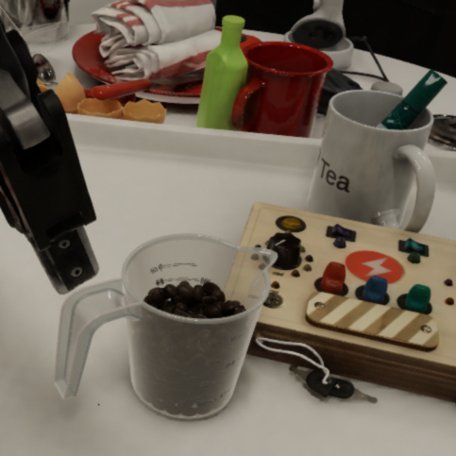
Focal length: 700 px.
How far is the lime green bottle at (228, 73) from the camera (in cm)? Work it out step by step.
Actual span ≈ 4.2 cm
Edge pixels: (204, 69), (246, 76)
Span in the image = √((246 − 204)² + (76 − 69)²) = 43 px
Distance = focal length × actual span / span in the image = 700 × 4.2 / 43 = 68.4 cm
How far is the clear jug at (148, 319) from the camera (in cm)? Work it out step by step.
Actual span ≈ 10.4 cm
Edge pixels: (62, 304), (250, 337)
Span in the image = √((250 − 62)² + (337 − 304)²) = 191 px
Distance = focal length × actual span / span in the image = 700 × 10.4 / 191 = 38.1 cm
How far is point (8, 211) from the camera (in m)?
0.331
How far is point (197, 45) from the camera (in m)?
0.828
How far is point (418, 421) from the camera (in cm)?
42.6
